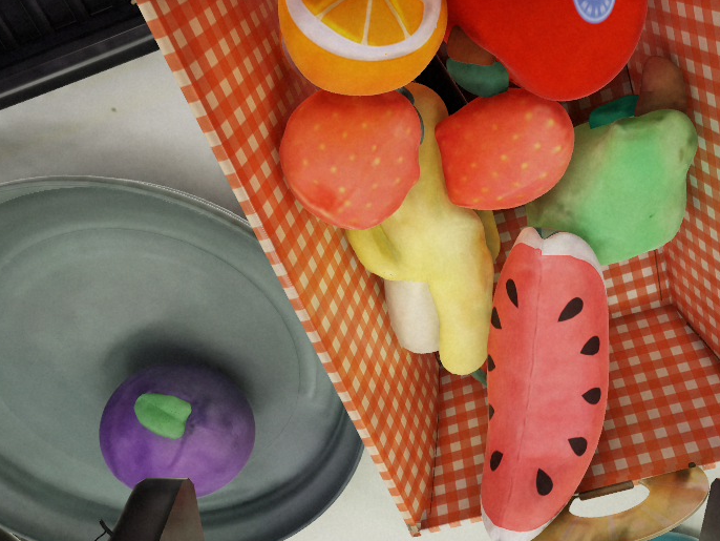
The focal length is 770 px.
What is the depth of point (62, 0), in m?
0.32
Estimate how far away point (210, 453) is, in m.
0.38
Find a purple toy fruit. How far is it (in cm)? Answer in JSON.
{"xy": [202, 433], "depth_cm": 37.4}
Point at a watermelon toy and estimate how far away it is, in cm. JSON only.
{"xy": [554, 373], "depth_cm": 31.2}
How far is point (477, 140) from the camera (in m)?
0.29
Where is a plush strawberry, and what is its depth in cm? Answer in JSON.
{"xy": [475, 143], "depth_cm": 28.8}
